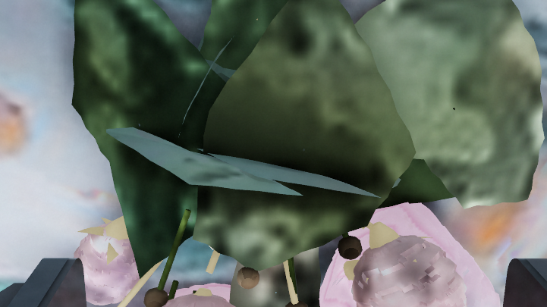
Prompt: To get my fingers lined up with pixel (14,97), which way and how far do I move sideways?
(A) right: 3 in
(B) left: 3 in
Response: (B)

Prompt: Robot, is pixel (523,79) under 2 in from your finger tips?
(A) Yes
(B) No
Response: (B)

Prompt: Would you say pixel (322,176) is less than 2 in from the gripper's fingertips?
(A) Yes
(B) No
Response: (A)

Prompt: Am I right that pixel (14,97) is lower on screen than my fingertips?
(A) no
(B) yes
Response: (A)

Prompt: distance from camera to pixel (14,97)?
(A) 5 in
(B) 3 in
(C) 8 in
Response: (C)

